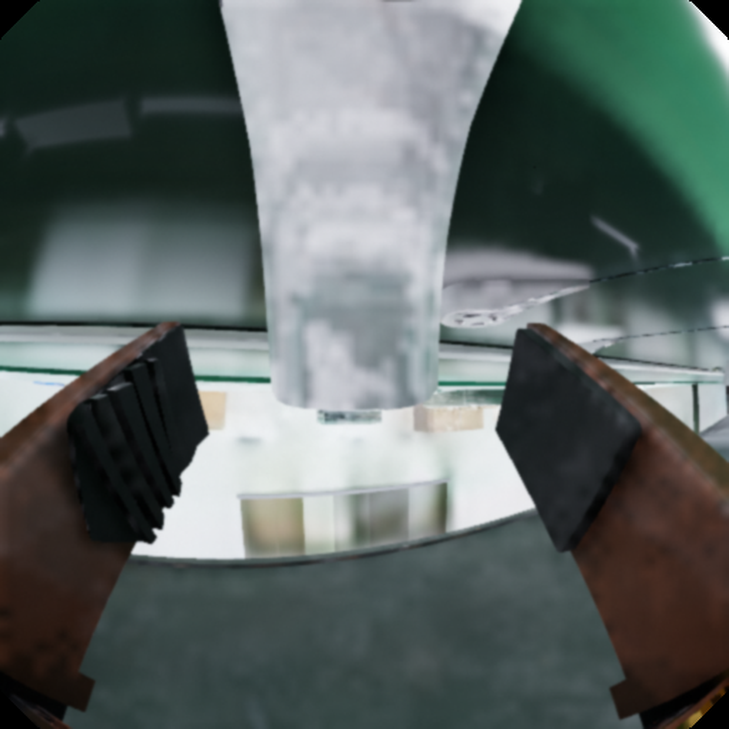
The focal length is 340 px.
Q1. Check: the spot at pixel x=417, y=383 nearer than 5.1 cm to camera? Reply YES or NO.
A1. NO

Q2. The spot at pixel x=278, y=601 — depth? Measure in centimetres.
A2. around 49.2 cm

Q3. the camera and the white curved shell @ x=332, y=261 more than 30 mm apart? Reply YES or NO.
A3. YES

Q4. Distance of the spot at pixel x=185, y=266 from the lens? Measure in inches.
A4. around 5.8 in

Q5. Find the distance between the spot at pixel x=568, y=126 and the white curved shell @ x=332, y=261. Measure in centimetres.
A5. around 7.4 cm

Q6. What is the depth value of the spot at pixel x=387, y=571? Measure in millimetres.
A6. around 631 mm

